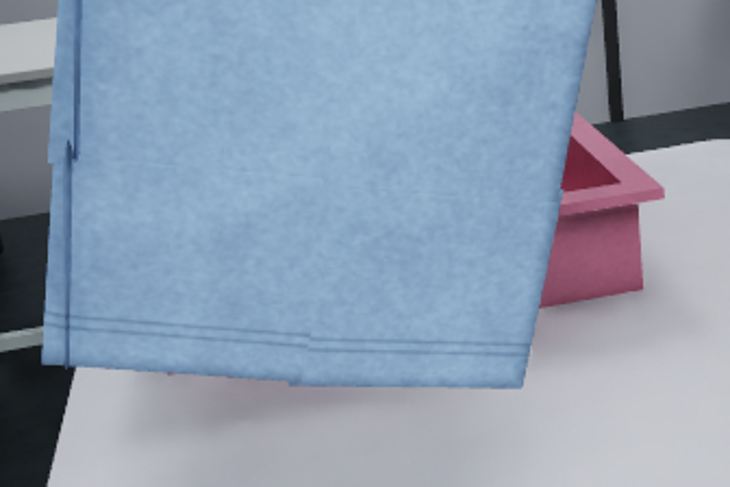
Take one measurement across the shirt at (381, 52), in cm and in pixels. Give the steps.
Real size ≈ 16.4 cm
Opposite edges: (56, 44), (584, 58)
Size in pixels = √((584 − 56)² + (58 − 44)²) = 528 px
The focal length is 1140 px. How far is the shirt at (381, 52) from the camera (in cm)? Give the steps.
Depth = focal length × real size ÷ size in pixels = 1140 × 16.4 ÷ 528 = 35.4 cm
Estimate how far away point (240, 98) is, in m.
0.351
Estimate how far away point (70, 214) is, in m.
0.352
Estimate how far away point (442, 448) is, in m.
0.617
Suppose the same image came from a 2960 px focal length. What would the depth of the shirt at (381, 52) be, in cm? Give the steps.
Depth = focal length × real size ÷ size in pixels = 2960 × 16.4 ÷ 528 = 91.9 cm
